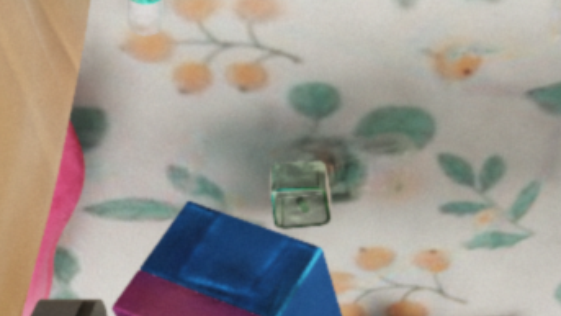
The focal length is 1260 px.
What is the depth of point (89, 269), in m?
0.61
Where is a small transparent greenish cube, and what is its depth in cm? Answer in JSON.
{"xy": [291, 205], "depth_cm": 55.1}
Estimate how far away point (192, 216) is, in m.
0.50
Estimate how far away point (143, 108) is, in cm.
53.0
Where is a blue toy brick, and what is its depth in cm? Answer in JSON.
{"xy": [221, 261], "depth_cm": 48.3}
